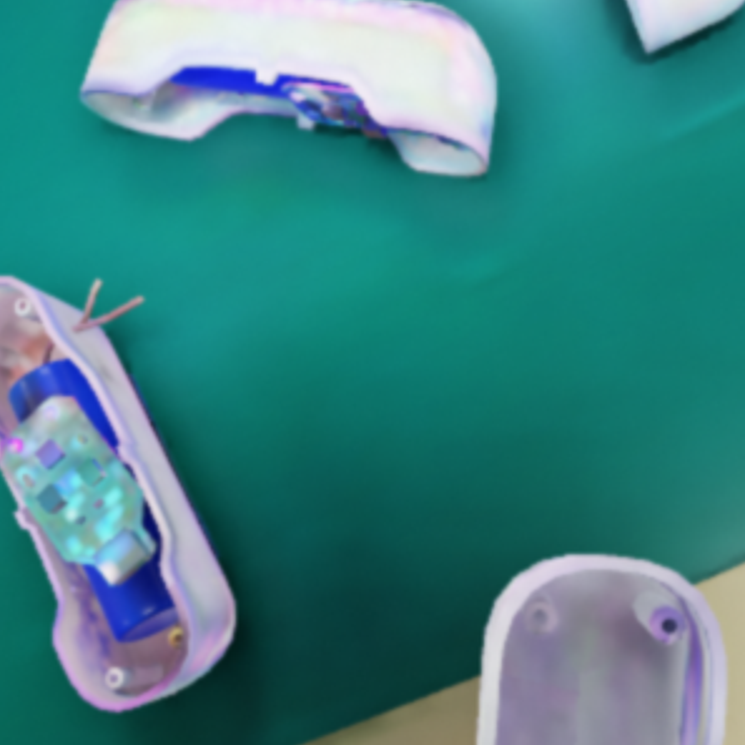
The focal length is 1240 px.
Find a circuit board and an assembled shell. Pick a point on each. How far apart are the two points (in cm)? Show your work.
Circuit board: at (68, 495), depth ~ 24.8 cm
Assembled shell: at (232, 43), depth ~ 25.9 cm
Gap in the image plane ~ 9.8 cm
Depth gap = 25.9 - 24.8 = 1.1 cm
Distance = sqrt(gap in the image plane**2 + depth gap**2) = sqrt(9.8**2 + 1.1**2) = 9.9 cm
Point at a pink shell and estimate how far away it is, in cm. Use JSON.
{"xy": [8, 317], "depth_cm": 26.8}
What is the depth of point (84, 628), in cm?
24.5
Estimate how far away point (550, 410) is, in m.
0.257
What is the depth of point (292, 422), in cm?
26.8
